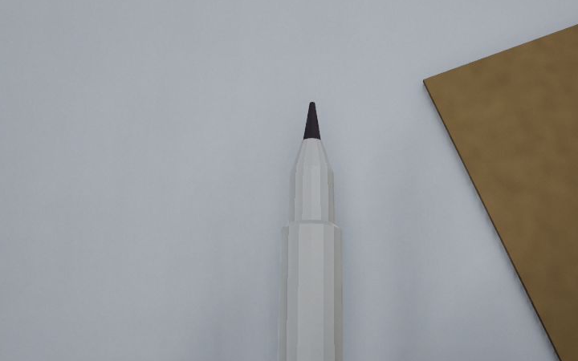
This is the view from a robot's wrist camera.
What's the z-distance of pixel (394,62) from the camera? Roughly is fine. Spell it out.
Seventeen centimetres
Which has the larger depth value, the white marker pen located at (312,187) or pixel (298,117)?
Pixel (298,117)
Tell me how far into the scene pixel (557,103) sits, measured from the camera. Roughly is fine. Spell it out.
Seventeen centimetres
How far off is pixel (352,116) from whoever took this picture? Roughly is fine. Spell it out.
Seventeen centimetres
